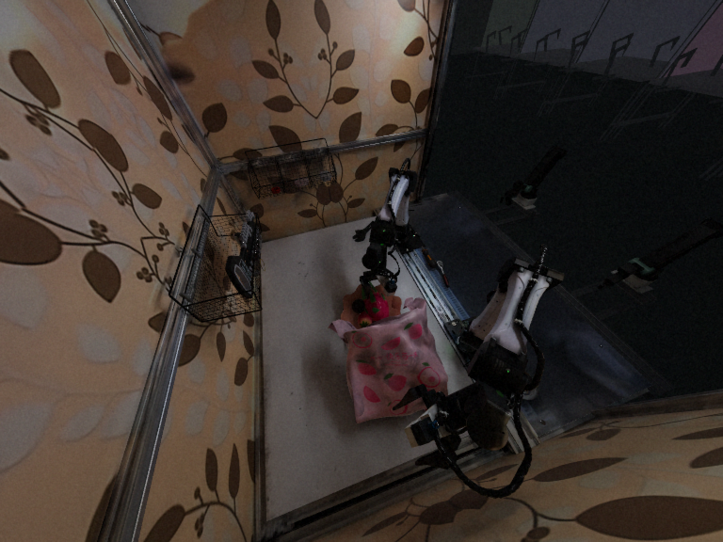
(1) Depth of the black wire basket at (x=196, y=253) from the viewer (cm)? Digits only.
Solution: 58.3
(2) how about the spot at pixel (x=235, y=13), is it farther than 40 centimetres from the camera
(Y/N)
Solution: Y
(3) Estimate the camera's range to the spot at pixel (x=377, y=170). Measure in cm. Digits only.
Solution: 117.3
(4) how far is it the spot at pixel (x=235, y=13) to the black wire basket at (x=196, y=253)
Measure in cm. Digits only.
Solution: 74.7
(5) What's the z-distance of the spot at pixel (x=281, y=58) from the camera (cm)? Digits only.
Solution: 75.5
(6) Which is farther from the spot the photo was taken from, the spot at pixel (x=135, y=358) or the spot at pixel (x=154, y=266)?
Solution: spot at pixel (x=154, y=266)
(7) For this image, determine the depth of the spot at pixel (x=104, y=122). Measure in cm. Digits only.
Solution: 45.2
